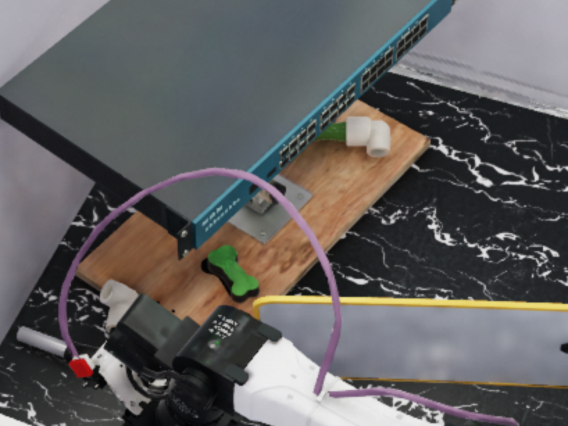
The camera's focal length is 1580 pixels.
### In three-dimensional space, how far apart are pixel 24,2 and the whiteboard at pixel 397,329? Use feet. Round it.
2 feet

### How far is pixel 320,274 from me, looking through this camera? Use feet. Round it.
6 feet

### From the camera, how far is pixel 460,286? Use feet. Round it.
6 feet

